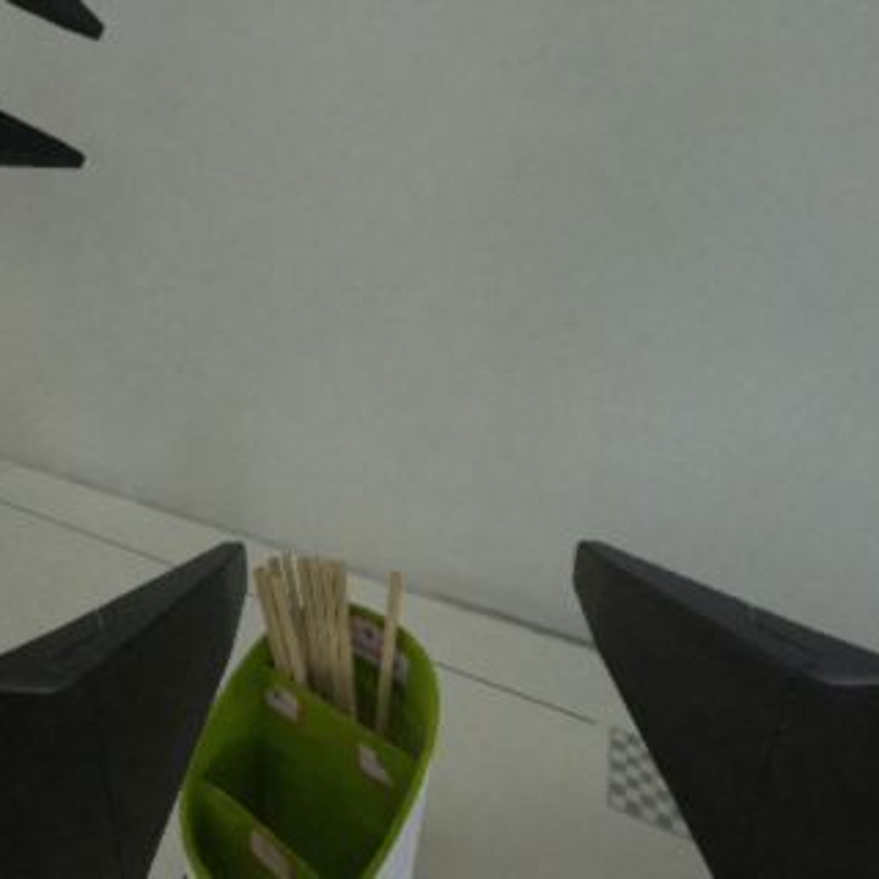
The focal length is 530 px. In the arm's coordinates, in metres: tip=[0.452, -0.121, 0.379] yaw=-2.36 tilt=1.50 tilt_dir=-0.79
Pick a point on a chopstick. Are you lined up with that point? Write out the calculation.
Chopstick: pixel (284, 608)
Where the gripper would land if lowered straight down: below the image
Error right in the image ≈ -0.046 m
Error up in the image ≈ 0.131 m
Image right, in the arm's axes = (cos(yaw), sin(yaw)) = (cos(-2.36), sin(-2.36)) = (-0.710, -0.704)
Image up, in the arm's axes = (-sin(yaw), cos(yaw)) = (0.704, -0.710)
Move = error right × image right + error up × image up = -0.046 × (-0.710, -0.704) + 0.131 × (0.704, -0.710) = (0.125, -0.061) m
Target = tip + move = (0.452, -0.121) + (0.125, -0.061) = (0.577, -0.182) m
Distance to move = √(0.125² + (-0.061)²) = 0.139 m
Lined up (within 0.02 m)? 0.139 ≥ 0.02, so no
